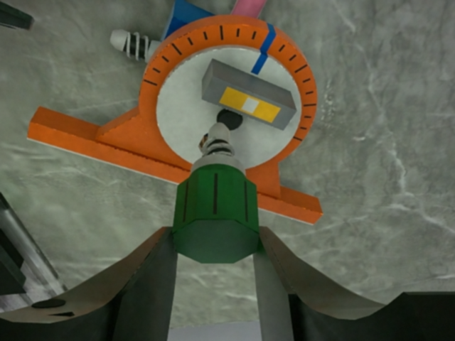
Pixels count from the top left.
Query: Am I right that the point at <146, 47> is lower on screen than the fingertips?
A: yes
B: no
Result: B: no
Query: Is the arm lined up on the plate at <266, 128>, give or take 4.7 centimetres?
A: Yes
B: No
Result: A: Yes
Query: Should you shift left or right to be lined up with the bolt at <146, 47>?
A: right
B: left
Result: B: left
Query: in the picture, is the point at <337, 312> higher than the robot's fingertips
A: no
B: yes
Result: A: no
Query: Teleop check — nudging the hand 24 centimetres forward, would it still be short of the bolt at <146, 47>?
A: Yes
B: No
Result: B: No
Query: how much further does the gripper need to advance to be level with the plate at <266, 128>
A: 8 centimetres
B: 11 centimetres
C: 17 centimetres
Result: A: 8 centimetres
